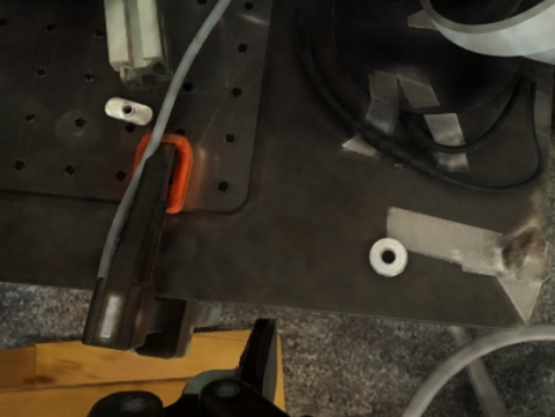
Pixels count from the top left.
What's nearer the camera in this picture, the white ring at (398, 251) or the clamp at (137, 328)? the clamp
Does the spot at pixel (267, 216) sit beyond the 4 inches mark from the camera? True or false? true
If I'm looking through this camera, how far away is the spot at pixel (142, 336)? ~22.7 centimeters
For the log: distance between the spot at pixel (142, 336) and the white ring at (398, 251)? ~12.8 centimeters
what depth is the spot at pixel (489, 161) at ~26.6 centimeters
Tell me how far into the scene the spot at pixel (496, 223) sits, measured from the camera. ~26.0 centimeters
